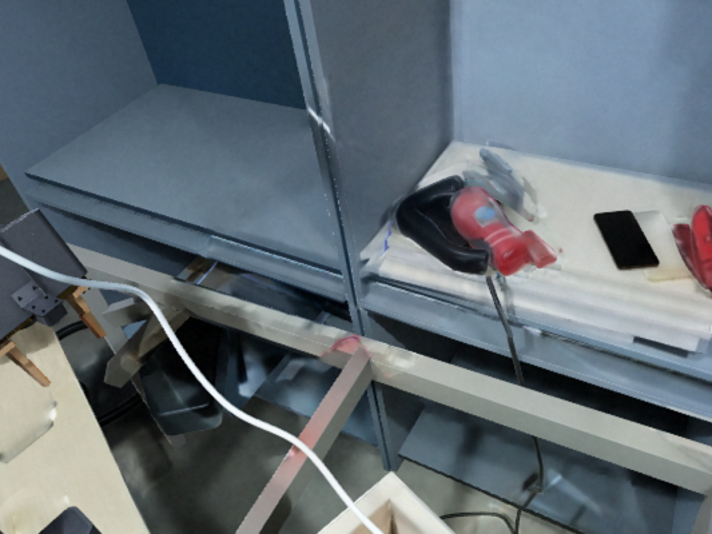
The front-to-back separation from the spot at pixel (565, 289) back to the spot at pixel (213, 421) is 28 cm.
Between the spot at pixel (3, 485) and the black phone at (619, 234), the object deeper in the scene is the black phone at (619, 234).
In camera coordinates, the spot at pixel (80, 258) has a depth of 128 cm.
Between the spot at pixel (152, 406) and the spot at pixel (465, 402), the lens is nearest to the spot at pixel (465, 402).
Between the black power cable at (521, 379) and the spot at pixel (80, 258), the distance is 91 cm.
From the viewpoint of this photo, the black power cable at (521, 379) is 103 cm away.
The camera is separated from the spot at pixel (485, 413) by 91 cm.
